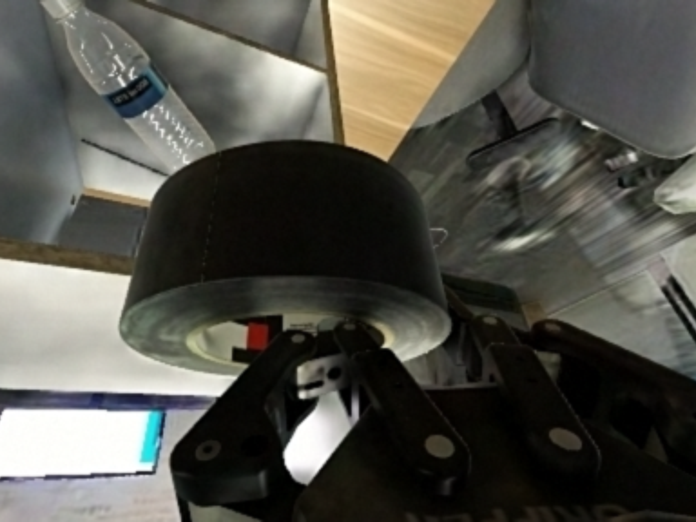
Input: What is the distance between the camera and the clear plastic water bottle at (176,131) (cm)? Roughly is fine. Reply in plain English.
Output: The camera depth at the clear plastic water bottle at (176,131) is 39 cm.
Input: From this vantage point, how far off is the tape roll at (243,281) (cm)? Roughly is fine. Reply in plain English.
Output: The distance between the camera and the tape roll at (243,281) comes out to 9 cm.
Input: the depth at pixel (434,396) (cm)? Roughly is fine. Reply in plain English.
Output: The z-distance from the camera to pixel (434,396) is 9 cm.
Input: Which is farther from the spot the photo was taken from, pixel (289,133) or pixel (410,44)? Reply in plain English.
Output: Between pixel (289,133) and pixel (410,44), the greater distance from the camera belongs to pixel (410,44).
Input: Estimate the distance that separates the tape roll at (243,281) and the clear plastic water bottle at (176,131). Use cm. Roughly is fine. Reply in plain English.
Output: distance from the tape roll at (243,281) to the clear plastic water bottle at (176,131) is roughly 38 cm
